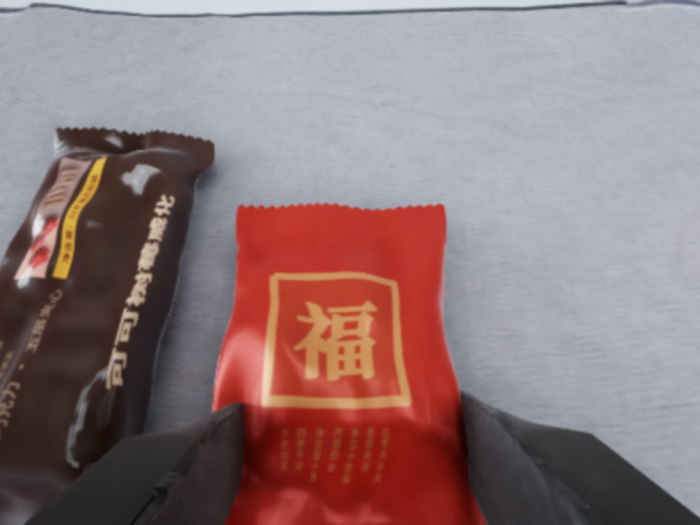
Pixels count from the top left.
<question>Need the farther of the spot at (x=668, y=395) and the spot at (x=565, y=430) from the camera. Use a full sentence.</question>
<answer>Checking the spot at (x=668, y=395) against the spot at (x=565, y=430), the farther from the camera turns out to be the spot at (x=668, y=395).</answer>
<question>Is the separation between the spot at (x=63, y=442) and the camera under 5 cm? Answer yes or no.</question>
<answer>no</answer>
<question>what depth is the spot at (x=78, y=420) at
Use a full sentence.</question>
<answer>In camera coordinates, the spot at (x=78, y=420) has a depth of 8 cm.</answer>
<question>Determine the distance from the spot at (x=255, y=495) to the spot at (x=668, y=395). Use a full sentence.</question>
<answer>Measured point to point, the spot at (x=255, y=495) and the spot at (x=668, y=395) are 11 cm apart.</answer>
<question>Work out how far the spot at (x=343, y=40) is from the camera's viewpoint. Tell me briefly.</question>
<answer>The spot at (x=343, y=40) sits 18 cm from the camera.</answer>
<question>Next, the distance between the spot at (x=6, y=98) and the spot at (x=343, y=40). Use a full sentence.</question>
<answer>In the real scene, the spot at (x=6, y=98) and the spot at (x=343, y=40) are separated by 15 cm, point to point.</answer>
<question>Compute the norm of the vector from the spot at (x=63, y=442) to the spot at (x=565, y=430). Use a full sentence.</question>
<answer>The real-world distance between the spot at (x=63, y=442) and the spot at (x=565, y=430) is approximately 10 cm.</answer>
